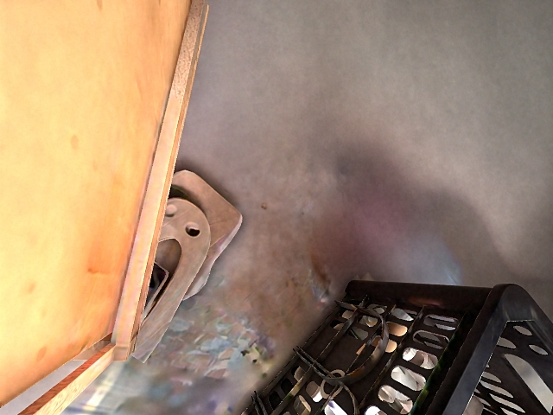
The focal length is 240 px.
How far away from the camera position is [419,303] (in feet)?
0.830

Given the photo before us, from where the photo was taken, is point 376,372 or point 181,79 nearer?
point 376,372

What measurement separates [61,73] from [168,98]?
0.177m

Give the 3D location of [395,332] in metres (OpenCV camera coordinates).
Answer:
(0.133, 0.139, 0.264)

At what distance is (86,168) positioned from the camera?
0.391 feet

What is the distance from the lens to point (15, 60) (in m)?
0.072

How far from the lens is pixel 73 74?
9.8cm

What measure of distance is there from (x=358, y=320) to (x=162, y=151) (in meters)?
0.315

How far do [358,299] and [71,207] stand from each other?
0.350 m

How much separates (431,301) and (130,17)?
33.4 cm

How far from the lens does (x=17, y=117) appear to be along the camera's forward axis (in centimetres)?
7.5

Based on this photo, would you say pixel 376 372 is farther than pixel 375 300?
No

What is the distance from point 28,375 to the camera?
9.9 centimetres

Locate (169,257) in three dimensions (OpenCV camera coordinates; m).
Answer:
(-0.138, 0.064, 0.306)

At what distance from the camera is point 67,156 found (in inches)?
4.05

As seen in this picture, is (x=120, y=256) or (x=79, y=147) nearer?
(x=79, y=147)

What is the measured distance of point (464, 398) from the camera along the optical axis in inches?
6.13
